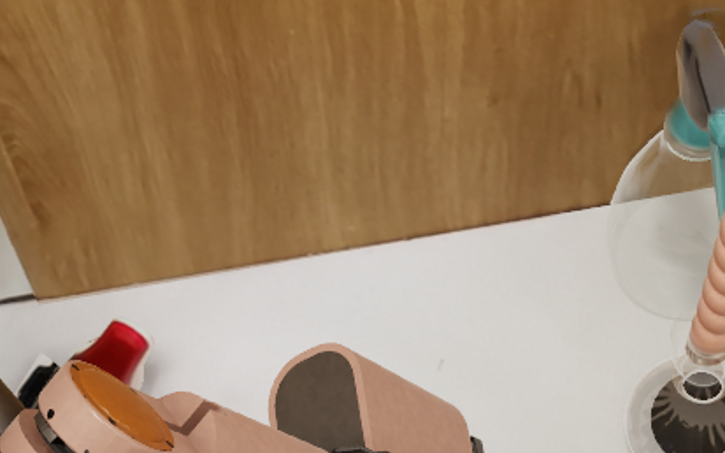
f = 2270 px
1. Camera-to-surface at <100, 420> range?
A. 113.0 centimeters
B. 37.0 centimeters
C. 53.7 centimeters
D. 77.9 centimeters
D
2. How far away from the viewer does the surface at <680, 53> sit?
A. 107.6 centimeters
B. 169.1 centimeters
A
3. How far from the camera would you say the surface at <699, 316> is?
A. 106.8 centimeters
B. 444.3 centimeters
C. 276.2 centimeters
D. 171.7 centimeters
A
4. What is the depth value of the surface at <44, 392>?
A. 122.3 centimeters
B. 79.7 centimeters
B
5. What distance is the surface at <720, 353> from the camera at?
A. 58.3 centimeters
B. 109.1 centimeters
B
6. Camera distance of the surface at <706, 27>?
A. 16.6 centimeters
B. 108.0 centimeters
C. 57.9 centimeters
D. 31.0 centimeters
B
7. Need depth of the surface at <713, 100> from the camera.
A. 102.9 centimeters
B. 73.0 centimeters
A
